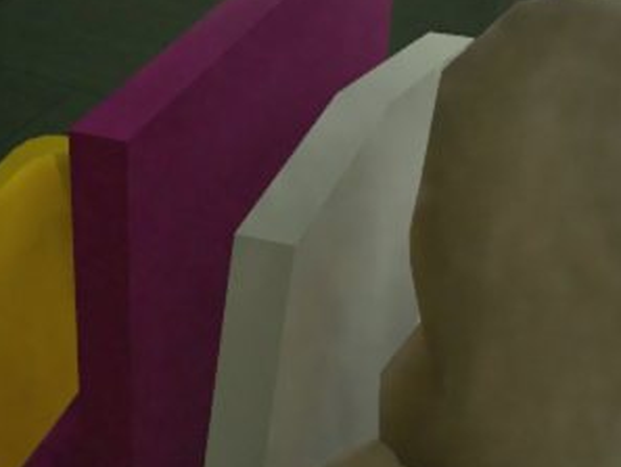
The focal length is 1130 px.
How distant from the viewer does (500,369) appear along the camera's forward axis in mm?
101

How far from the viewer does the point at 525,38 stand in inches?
4.05

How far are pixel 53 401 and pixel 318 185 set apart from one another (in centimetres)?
17.6

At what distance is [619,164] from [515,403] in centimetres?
2.5

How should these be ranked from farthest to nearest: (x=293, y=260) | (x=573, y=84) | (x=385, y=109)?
(x=385, y=109), (x=293, y=260), (x=573, y=84)

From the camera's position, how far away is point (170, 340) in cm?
15.2

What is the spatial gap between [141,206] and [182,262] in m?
0.015

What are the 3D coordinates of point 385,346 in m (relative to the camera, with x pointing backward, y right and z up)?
(-0.179, 0.012, -0.018)

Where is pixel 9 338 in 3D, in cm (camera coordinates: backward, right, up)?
(-27.0, -7.2, -2.5)

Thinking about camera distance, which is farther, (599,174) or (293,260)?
(293,260)

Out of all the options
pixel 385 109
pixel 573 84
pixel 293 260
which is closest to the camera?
pixel 573 84

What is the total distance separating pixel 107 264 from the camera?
13.9cm

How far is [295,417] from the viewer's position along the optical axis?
0.477ft

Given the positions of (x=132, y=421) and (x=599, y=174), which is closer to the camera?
(x=599, y=174)

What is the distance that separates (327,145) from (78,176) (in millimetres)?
33

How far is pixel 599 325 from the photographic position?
0.329 feet

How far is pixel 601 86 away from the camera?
0.336 ft

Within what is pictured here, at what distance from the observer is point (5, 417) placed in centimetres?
27.6

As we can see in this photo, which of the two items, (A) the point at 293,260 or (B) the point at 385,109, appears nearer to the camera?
(A) the point at 293,260

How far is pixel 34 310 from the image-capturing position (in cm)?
27.8

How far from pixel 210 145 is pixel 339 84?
0.047 meters

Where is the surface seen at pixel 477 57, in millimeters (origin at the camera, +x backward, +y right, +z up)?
(-110, 16, 17)
